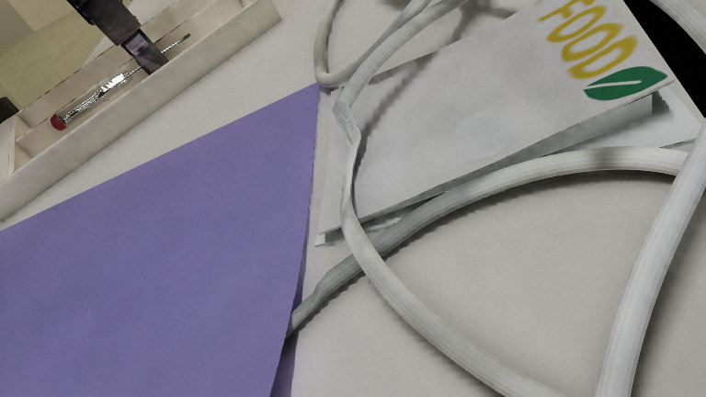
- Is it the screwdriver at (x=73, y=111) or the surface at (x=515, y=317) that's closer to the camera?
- The surface at (x=515, y=317)
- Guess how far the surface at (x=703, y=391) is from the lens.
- 0.166 m
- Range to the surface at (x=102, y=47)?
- 0.825 m
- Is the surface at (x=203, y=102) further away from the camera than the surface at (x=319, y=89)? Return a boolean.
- True
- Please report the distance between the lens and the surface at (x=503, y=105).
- 0.285 m
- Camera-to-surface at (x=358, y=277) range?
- 0.264 m
